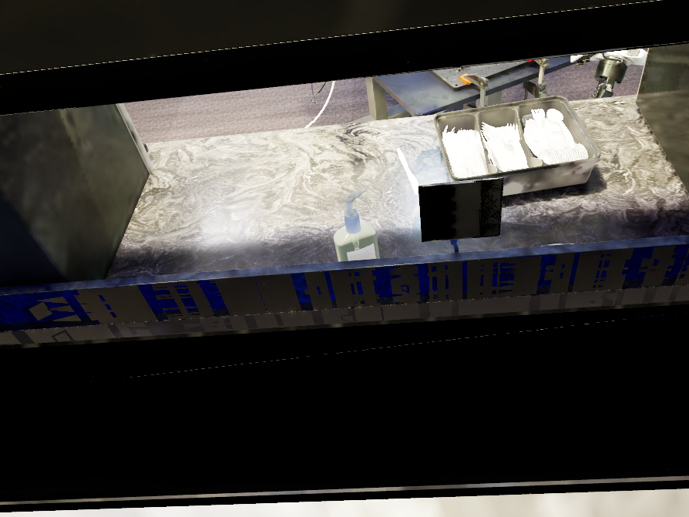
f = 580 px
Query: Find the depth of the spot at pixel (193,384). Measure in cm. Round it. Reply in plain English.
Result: The spot at pixel (193,384) sits 127 cm from the camera.
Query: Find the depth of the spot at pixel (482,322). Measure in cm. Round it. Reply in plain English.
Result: The spot at pixel (482,322) sits 108 cm from the camera.
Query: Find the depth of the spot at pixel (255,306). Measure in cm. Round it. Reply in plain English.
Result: The spot at pixel (255,306) sits 106 cm from the camera.
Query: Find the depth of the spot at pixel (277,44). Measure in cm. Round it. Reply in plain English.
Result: The spot at pixel (277,44) sits 70 cm from the camera.
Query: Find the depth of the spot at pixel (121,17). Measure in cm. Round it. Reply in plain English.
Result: The spot at pixel (121,17) sits 68 cm from the camera.
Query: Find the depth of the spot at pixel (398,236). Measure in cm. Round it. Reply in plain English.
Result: The spot at pixel (398,236) sits 117 cm from the camera.
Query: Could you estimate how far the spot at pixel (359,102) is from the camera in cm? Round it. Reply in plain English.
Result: The distance from the camera to the spot at pixel (359,102) is 311 cm.
